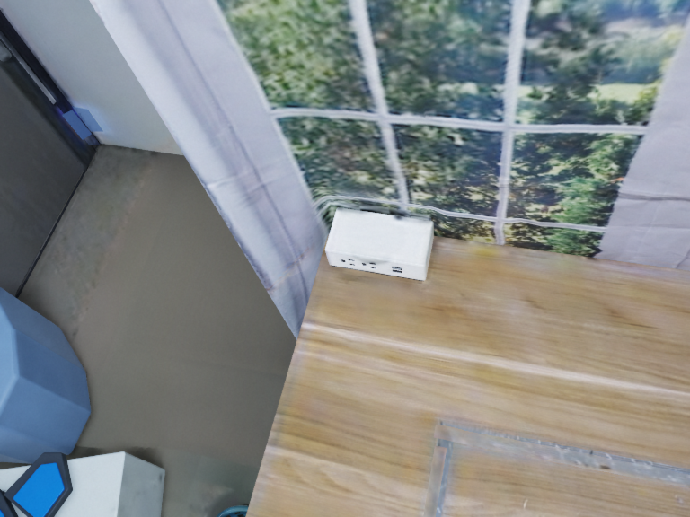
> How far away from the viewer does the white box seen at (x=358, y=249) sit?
About 33.2 inches.
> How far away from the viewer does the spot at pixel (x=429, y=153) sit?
About 27.7 inches.
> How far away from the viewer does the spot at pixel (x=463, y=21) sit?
About 20.4 inches.
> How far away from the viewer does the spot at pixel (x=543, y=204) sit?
About 29.5 inches.
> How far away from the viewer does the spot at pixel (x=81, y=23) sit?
About 66.5 inches.
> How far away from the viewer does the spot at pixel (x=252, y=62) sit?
About 24.2 inches.
